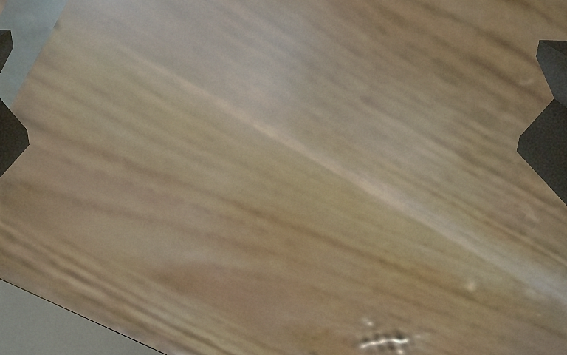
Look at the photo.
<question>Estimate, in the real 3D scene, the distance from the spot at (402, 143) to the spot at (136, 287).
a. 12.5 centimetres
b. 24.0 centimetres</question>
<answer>a</answer>
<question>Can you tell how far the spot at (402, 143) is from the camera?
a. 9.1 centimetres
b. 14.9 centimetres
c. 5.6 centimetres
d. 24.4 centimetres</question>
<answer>d</answer>
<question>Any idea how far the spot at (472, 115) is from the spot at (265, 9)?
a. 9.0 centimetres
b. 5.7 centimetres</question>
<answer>a</answer>
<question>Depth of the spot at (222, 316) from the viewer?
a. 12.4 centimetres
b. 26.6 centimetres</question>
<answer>b</answer>
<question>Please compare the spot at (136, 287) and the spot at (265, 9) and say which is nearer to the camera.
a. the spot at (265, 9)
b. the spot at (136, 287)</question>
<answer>a</answer>
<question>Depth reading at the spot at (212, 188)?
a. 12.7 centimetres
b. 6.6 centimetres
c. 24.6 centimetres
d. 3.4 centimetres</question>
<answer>c</answer>
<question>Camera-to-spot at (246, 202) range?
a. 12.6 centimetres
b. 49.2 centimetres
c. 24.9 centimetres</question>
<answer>c</answer>
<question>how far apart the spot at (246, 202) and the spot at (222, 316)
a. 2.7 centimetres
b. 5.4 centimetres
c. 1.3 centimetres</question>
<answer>b</answer>
